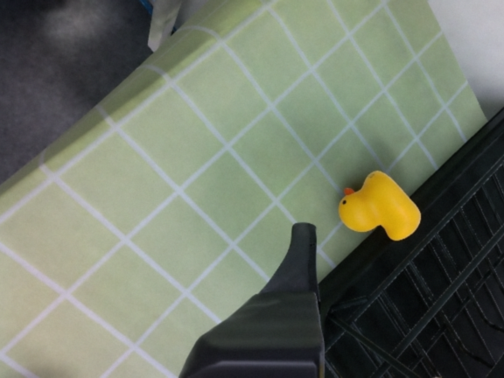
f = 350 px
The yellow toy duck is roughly 4cm across.
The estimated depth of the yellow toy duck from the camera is 23cm.
